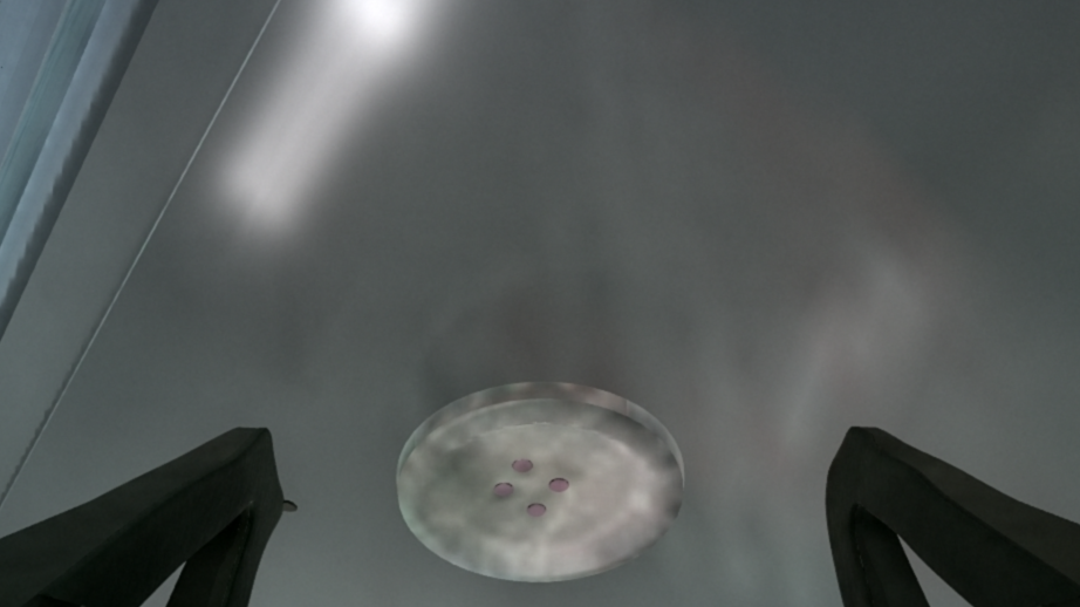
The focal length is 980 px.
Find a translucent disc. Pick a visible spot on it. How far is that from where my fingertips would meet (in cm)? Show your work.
Where the fingertips would meet: pixel (555, 461), depth ≈ 14.6 cm
Translucent disc: pixel (546, 450), depth ≈ 14.9 cm
Forward = object depth - fingertip depth = 14.9 - 14.6 = 0.3 cm
Right of the fingertips ≈ -0.1 cm
Down from the fingertips ≈ -0.1 cm
Total distance = √(forward² + right² + down²) = √(0.3² + (-0.1)² + (-0.1)²) = 0.3 cm
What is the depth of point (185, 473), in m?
0.117
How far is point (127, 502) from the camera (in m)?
0.108
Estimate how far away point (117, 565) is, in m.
0.097
